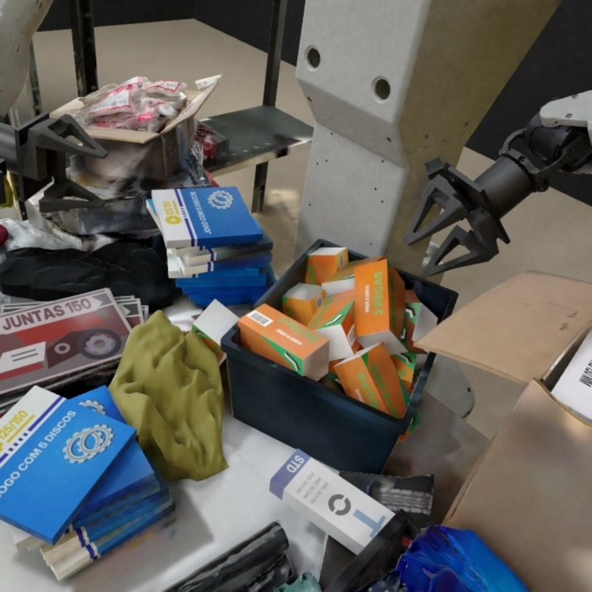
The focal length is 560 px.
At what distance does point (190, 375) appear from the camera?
66.5 cm

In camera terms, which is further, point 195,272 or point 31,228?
point 31,228

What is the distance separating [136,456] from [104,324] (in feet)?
0.608

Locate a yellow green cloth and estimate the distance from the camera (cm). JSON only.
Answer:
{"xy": [160, 391], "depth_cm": 64.4}

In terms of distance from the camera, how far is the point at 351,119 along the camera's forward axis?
0.772 m

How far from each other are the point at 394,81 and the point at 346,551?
0.528 meters

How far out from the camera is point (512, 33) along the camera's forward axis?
0.788 meters

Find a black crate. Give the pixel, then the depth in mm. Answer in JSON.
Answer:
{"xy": [286, 415], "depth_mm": 658}

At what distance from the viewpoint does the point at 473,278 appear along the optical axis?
2.351 m

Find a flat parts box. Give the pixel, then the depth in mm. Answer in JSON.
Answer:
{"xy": [183, 207], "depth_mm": 774}

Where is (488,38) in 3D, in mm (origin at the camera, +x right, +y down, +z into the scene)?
(255, -341, 748)

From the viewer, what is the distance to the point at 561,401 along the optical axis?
0.415 metres

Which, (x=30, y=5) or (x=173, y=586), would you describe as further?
(x=30, y=5)

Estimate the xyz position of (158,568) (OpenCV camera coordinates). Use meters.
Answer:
(-0.136, 0.269, 0.557)

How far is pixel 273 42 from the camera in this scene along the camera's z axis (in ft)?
6.737

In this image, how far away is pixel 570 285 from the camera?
0.564m

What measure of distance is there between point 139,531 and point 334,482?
0.680 feet

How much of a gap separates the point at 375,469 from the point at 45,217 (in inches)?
24.97

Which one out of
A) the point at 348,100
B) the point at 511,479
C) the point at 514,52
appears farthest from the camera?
the point at 514,52

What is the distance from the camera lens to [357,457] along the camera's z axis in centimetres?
64.2
